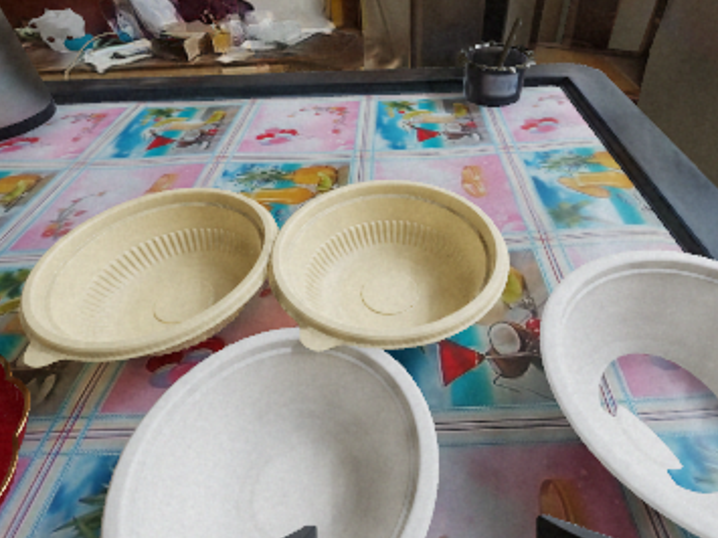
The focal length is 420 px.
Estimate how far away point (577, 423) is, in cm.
17.3
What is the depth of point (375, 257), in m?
0.327
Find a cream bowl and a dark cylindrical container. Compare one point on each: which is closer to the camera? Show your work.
Cream bowl: pixel (114, 278), depth ≈ 30.4 cm
Dark cylindrical container: pixel (496, 92), depth ≈ 51.3 cm
Compare the depths: 30.4 < 51.3
Closer: cream bowl
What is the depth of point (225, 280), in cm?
31.6
